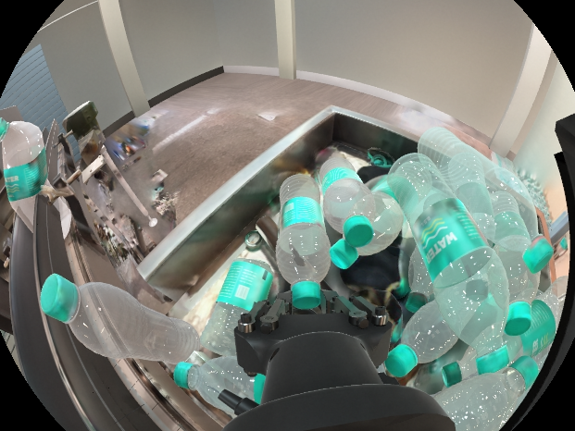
Input: How far back from the lens is the large bottle seen at column 48, row 184 (m)? No need to be exact. Leave out the unit.
Output: 0.26
Input: Next, the distance between the unlabelled bottle seen at column 136, row 326 and the large bottle seen at column 48, row 184. Use m. No need to be exact. Leave out the unit.
Output: 0.46
Input: distance camera the unlabelled bottle seen at column 136, row 326
Use m. No need to be exact. Leave out the unit.
Output: 0.13
Input: Checking: how far is the spot at pixel column 430, row 244 from my camera right now (m)? No need to be exact. Leave out the unit.
Output: 0.17
Input: Which is at a greater distance from the camera, the spot at pixel column 255, row 354 or the spot at pixel column 219, row 257?
Output: spot at pixel column 219, row 257
Input: what depth is the spot at pixel column 73, row 233 at
Use m. No need to be exact. Leave out the unit.
Output: 0.31
